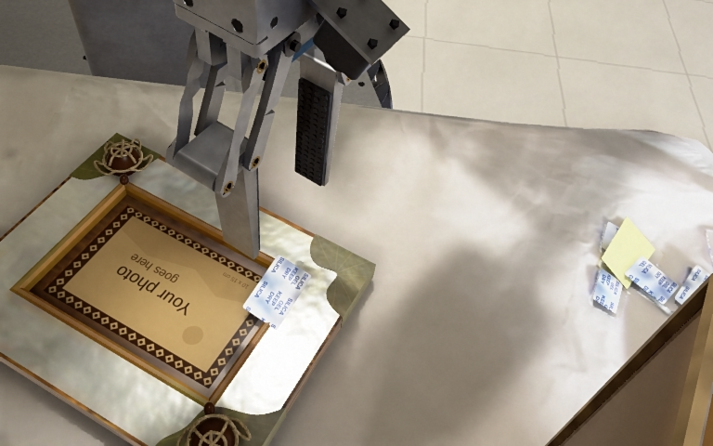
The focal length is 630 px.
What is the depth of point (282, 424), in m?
0.383
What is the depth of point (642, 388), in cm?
10.2
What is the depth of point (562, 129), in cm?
55.7
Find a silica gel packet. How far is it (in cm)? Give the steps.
Pixel: (261, 301)
Edges: (259, 318), (295, 265)
Size in pixels = sqrt((295 - 259)**2 + (318 - 265)**2) = 64 px
Physical size ~ 4.3 cm
Depth = focal length * physical size / size in pixels = 630 * 4.3 / 64 = 42.3 cm
